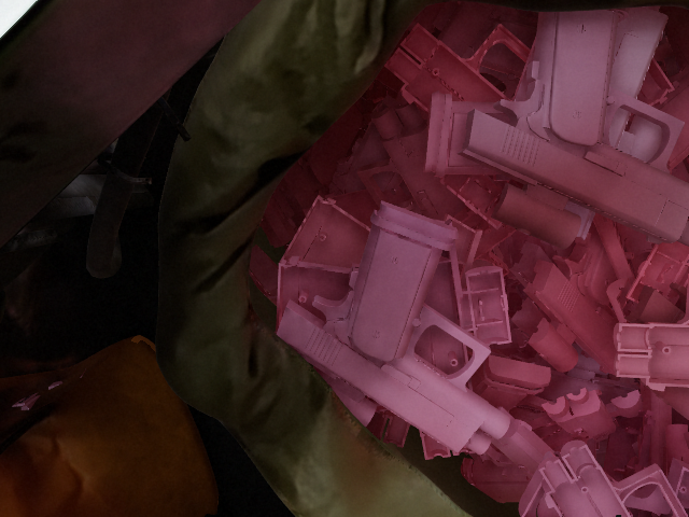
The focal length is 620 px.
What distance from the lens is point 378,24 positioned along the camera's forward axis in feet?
0.937

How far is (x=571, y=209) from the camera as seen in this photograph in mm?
352

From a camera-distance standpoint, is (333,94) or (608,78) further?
(608,78)

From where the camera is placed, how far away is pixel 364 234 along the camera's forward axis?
38.6 centimetres

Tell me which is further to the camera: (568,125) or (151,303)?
(151,303)

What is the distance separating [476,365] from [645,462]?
0.197 meters

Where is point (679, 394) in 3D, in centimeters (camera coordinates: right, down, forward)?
(19.7, 8.0, 36.7)

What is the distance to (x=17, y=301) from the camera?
103.1 cm

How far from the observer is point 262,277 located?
0.409 metres

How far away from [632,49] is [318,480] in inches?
11.60

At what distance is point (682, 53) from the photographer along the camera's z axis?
410 millimetres

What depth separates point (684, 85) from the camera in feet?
1.297

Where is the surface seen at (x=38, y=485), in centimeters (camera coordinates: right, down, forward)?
(-39.9, 29.5, 81.4)

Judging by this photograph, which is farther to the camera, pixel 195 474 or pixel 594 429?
pixel 195 474

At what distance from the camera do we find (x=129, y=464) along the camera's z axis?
2.993ft

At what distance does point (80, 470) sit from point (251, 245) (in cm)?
67.6

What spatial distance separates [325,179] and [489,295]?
15.9cm

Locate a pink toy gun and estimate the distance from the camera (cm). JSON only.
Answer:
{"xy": [567, 117], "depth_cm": 32.2}
